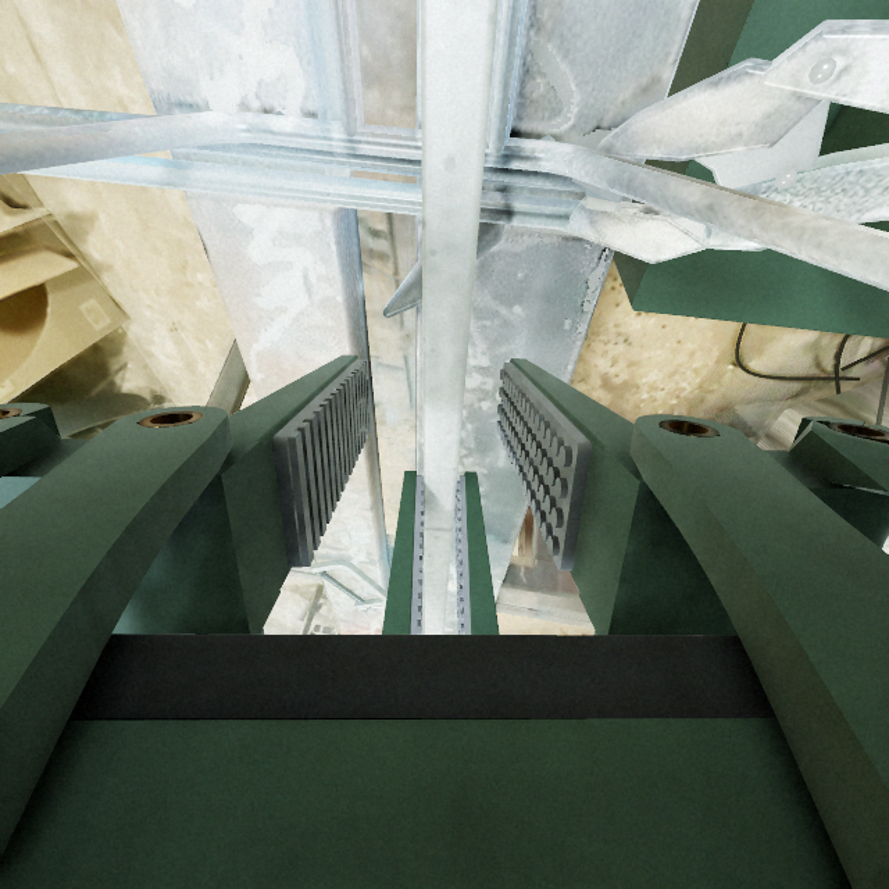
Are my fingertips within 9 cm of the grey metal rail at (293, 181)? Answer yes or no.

No.

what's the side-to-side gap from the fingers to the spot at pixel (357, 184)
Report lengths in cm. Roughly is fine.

3 cm to the left to line up with the spot at pixel (357, 184).

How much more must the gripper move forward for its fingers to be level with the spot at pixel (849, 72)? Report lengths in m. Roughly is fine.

About 0.02 m, forward only.

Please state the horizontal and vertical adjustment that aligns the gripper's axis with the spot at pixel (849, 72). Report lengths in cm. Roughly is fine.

In the gripper's own frame, pointing the fingers straight at the spot at pixel (849, 72) calls for a shift of 12 cm to the right and 9 cm up.

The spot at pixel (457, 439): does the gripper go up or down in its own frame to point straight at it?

In gripper coordinates, pointing straight at the spot at pixel (457, 439) requires the gripper to move down.

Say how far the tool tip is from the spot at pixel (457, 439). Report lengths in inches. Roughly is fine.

Roughly 1 in.

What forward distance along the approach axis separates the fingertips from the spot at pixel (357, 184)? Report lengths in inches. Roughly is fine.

About 4 in.

